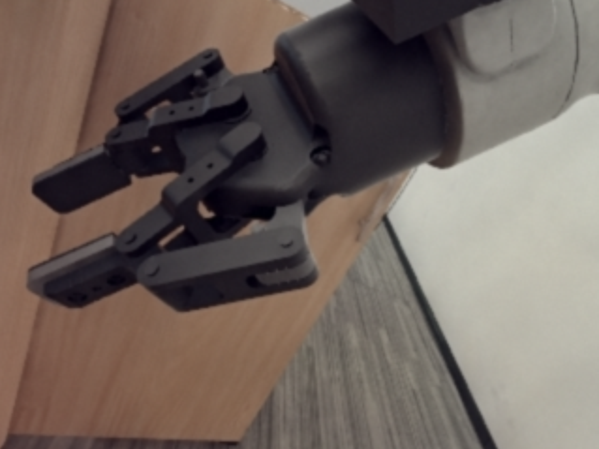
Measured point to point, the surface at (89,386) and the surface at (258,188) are 28 in apart.
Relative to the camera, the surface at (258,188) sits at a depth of 6 in.
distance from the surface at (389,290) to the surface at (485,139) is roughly 72 in
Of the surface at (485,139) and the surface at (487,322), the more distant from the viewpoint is the surface at (487,322).
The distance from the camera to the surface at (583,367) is 44 in.
